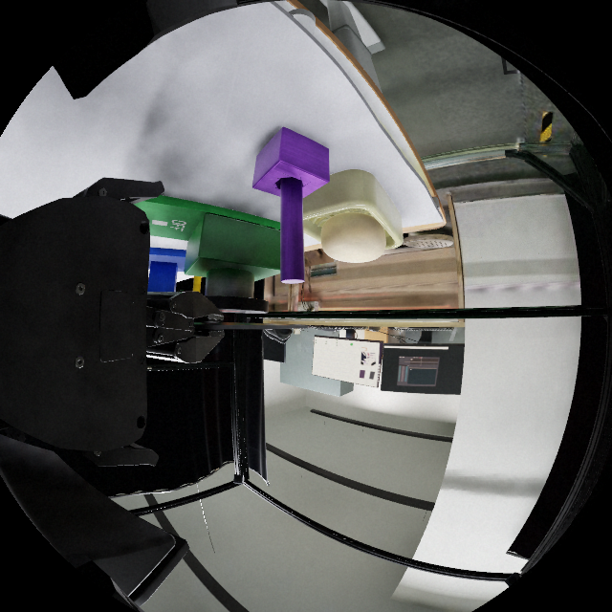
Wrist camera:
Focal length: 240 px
Which is nearer in depth, the round cream soap seen at (349, 235) or the purple block seen at (283, 146)?
(A) the round cream soap
(B) the purple block
B

Looking at this photo, what's the depth of the purple rod seen at (290, 226)?
(A) 3.5 centimetres
(B) 14.1 centimetres
(C) 7.0 centimetres
B

Find the distance between the point at (360, 159) and the camera.
(A) 15.8 centimetres
(B) 8.7 centimetres
A

